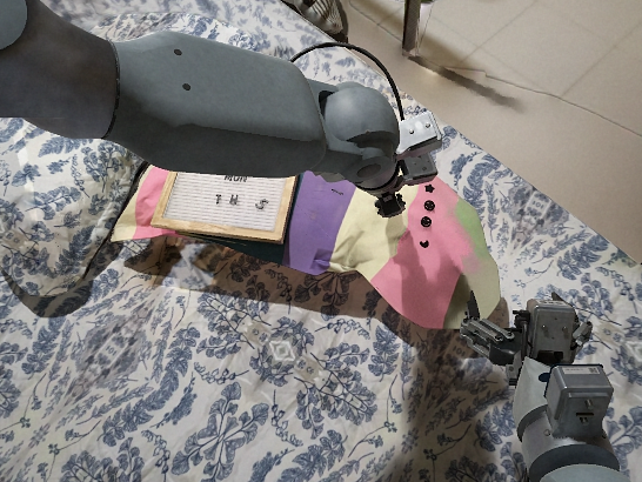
Is it the case that the wood framed letter board at (x=192, y=209) is closer to the camera than the point at (x=360, y=107)? Answer: No
In this picture, how far from the camera is the point at (x=302, y=252)? Answer: 0.820 metres
Which is more close to camera, the point at (x=365, y=108) or the point at (x=408, y=189)? Answer: The point at (x=365, y=108)
